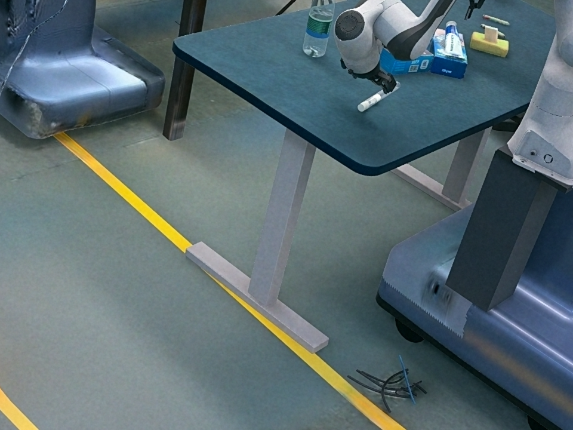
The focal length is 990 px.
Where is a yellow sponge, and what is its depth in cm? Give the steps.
Position in the image: (478, 37)
Endpoints: (470, 39), (508, 49)
Size in pixels = √((508 - 470)² + (49 - 39)²) = 39 px
Real size ≈ 11.6 cm
Distance = focal length · real size / size in pixels = 990 · 11.6 / 39 = 294.5 cm
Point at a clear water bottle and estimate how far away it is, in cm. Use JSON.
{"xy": [311, 39], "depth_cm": 268.4}
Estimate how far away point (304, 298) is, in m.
3.044
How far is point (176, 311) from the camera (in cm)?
287.5
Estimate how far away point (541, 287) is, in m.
2.740
